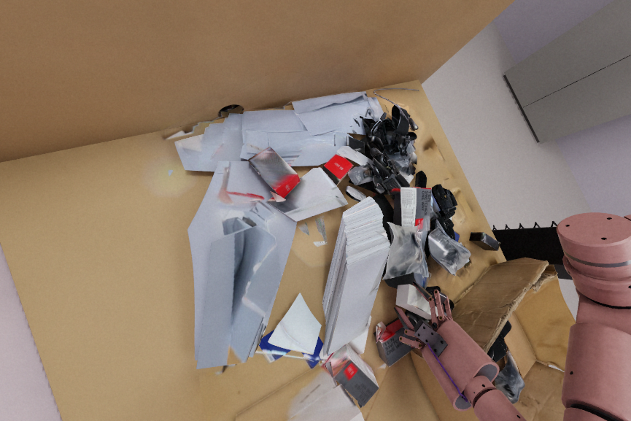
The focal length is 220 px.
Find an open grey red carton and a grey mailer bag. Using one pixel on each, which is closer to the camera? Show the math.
Open grey red carton: pixel (413, 211), depth: about 46.5 cm
Grey mailer bag: pixel (241, 272), depth: about 40.8 cm
Comparison: 40.8 < 46.5
Closer: grey mailer bag
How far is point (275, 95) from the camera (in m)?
0.51
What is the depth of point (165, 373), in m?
0.38
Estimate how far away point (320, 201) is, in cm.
46.8
